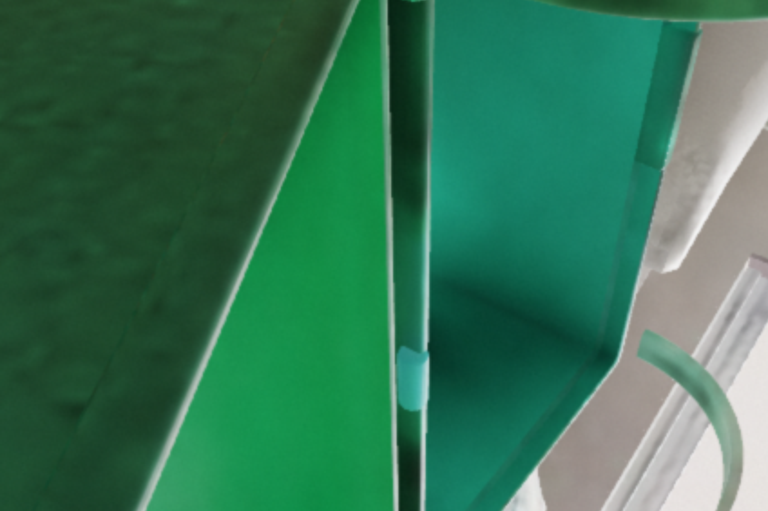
Is the TCP nearer the surface at (531, 46) or the surface at (319, 350)?
=> the surface at (319, 350)
